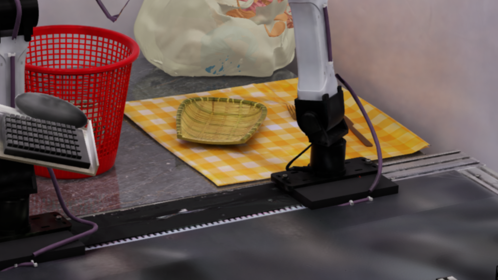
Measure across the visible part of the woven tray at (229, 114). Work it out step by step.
Actual size: about 16.5 cm
Edges: (175, 120), (264, 120)
Apparent size = 264 - 175 = 89 px
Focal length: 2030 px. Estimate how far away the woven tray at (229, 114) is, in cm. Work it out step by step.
Depth = focal length * actual size / apparent size = 2030 * 16.5 / 89 = 376.3 cm
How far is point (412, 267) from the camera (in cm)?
328.0
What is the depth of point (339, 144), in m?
3.57
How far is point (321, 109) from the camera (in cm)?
354.3
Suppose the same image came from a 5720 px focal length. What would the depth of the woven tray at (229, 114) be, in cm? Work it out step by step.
Depth = focal length * actual size / apparent size = 5720 * 16.5 / 89 = 1060.4 cm
